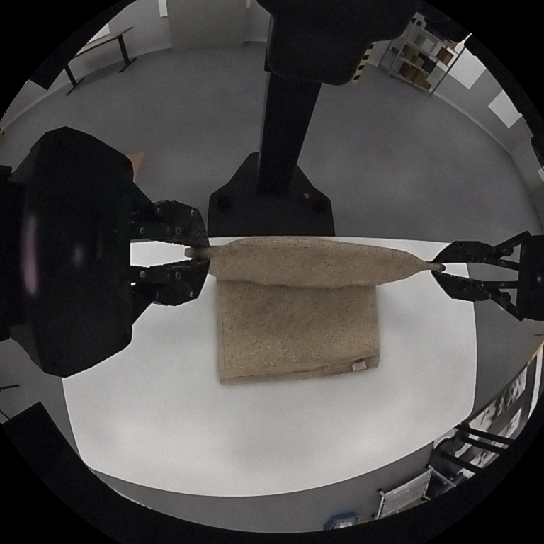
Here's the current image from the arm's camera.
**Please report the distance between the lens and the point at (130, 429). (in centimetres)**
30.3 centimetres

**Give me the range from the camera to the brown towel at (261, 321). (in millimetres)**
379 millimetres

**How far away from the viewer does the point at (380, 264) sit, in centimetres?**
26.3 centimetres

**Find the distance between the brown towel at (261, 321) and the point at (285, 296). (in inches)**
2.5 inches

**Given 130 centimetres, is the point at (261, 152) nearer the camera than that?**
yes

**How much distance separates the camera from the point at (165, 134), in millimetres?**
1428 millimetres

